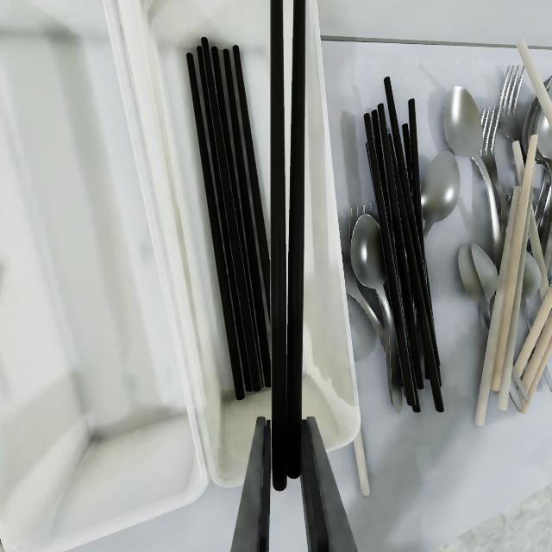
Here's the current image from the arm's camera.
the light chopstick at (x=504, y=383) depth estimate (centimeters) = 25.1
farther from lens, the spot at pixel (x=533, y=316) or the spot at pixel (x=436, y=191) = spot at pixel (x=533, y=316)
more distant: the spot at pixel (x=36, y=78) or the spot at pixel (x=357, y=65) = spot at pixel (x=357, y=65)
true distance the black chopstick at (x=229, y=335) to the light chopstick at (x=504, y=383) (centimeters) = 27.7
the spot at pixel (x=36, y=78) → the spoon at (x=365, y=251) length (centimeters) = 24.0
